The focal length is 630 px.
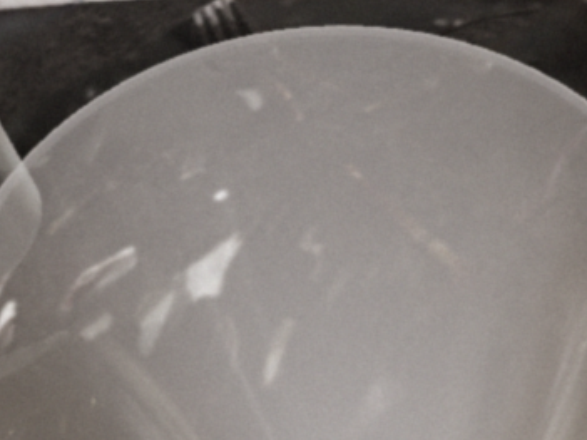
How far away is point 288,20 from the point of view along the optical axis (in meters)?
0.286

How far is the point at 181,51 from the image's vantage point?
281 millimetres

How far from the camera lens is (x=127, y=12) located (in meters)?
0.307

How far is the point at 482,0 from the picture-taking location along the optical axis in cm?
28.1
